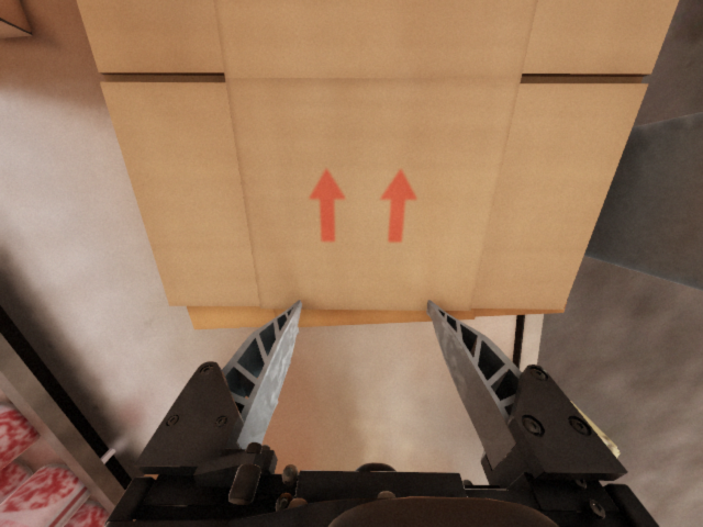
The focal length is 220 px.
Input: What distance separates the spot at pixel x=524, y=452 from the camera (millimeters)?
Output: The depth is 68mm.
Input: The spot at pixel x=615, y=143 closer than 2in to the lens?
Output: nope
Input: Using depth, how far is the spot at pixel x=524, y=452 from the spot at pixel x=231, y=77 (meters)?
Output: Roughly 0.19m.
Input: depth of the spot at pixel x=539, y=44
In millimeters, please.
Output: The camera is 102mm from the spot at pixel x=539, y=44.
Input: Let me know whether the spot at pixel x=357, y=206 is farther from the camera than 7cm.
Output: yep
